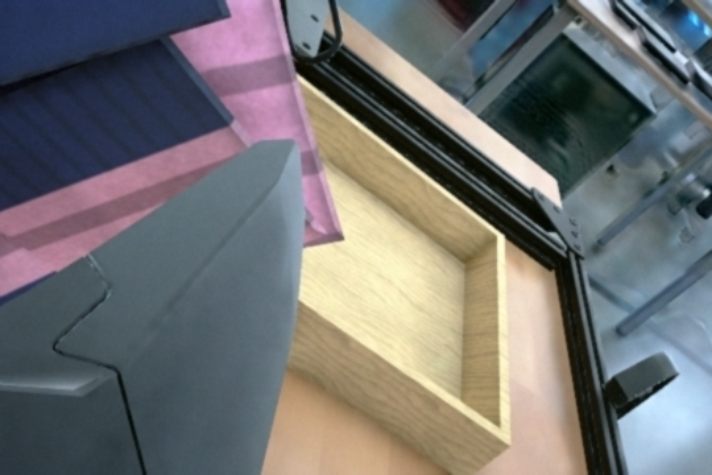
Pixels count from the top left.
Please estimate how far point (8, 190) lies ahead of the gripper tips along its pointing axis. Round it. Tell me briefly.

11 centimeters from the fingertips.

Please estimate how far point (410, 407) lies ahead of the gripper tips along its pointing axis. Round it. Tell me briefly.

29 centimeters from the fingertips.

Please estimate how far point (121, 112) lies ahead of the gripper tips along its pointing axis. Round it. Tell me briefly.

11 centimeters from the fingertips.

